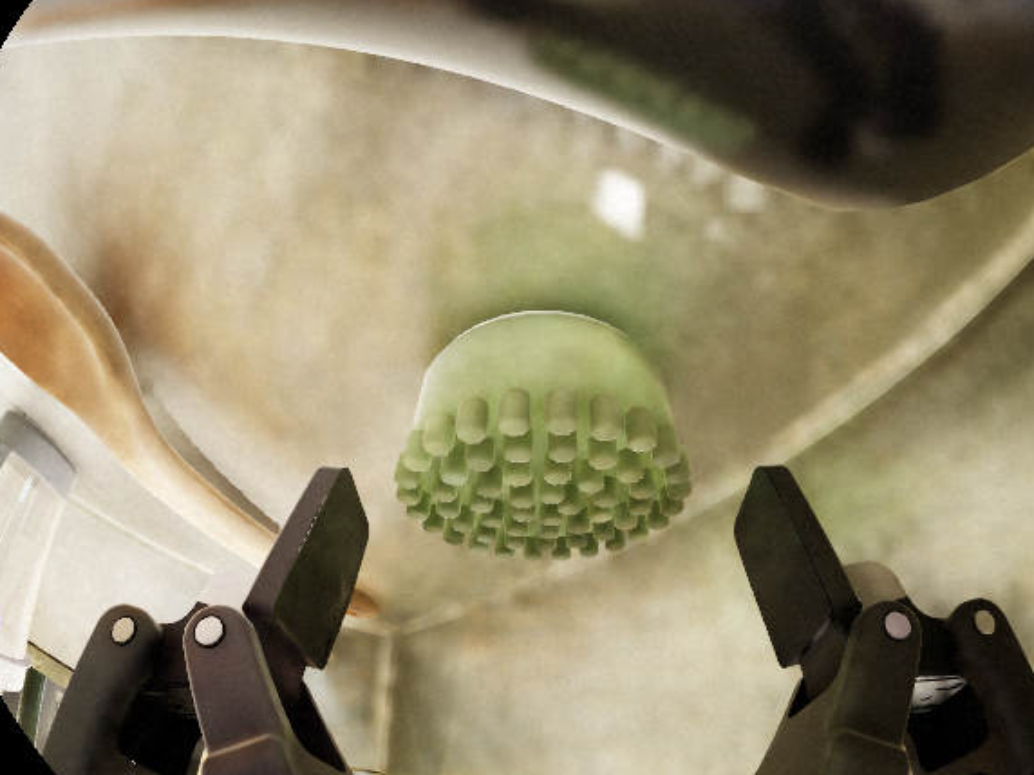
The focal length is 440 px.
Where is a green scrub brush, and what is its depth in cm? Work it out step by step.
Pixel: (592, 441)
Edges: (408, 436), (677, 436)
Apparent span = 677 - 408 = 269 px
Physical span ≈ 4.8 cm
Distance = focal length * physical span / apparent span = 440 * 4.8 / 269 = 7.9 cm
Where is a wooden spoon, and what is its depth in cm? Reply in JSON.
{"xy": [73, 367], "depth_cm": 8.0}
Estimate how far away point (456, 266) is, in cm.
8.2
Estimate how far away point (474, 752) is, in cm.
16.6
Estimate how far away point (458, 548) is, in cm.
17.6
